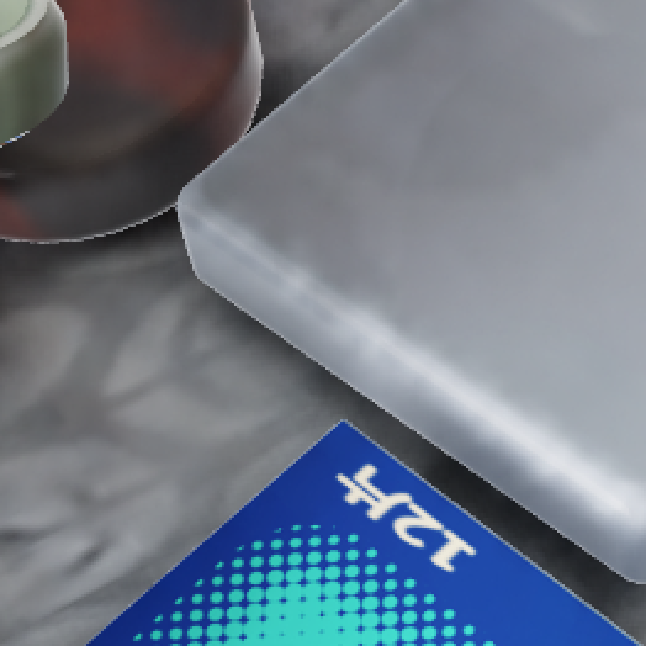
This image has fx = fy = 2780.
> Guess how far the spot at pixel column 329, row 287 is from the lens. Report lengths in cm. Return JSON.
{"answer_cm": 25}
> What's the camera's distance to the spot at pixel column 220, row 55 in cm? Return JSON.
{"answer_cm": 28}
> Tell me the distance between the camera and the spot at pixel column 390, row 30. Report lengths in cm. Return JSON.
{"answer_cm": 27}
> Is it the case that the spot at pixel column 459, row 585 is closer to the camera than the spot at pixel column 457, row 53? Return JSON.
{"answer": true}
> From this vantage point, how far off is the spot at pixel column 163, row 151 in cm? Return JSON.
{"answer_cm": 27}
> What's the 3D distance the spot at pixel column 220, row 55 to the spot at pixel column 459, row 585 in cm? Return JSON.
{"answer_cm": 7}
